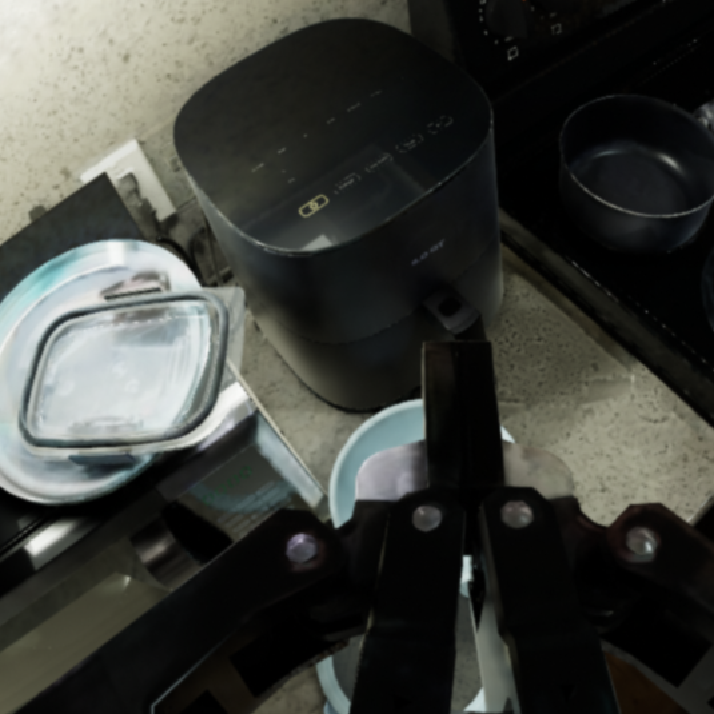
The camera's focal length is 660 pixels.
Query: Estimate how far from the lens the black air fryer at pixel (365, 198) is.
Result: 19.7in
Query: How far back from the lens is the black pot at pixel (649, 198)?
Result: 28.5in
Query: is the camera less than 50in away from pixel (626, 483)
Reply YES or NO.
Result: YES
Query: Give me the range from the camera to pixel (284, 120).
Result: 21.7in
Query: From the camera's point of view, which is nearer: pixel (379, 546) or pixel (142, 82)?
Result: pixel (379, 546)
